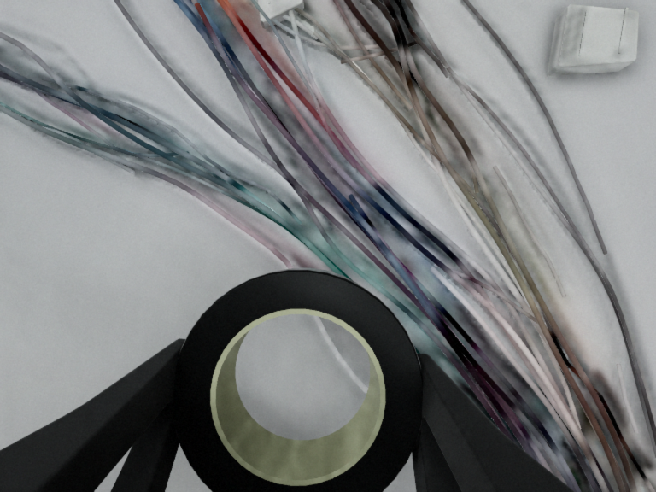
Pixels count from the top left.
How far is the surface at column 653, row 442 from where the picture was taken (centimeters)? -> Approximately 14.0 centimeters.
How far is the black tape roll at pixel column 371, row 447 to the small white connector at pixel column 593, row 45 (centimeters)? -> Approximately 15.0 centimeters.
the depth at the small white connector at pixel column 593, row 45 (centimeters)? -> Approximately 14.3 centimeters.
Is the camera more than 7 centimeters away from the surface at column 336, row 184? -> Yes.
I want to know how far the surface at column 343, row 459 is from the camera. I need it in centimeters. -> Approximately 9.6 centimeters.
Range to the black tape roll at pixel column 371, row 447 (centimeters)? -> Approximately 9.3 centimeters.
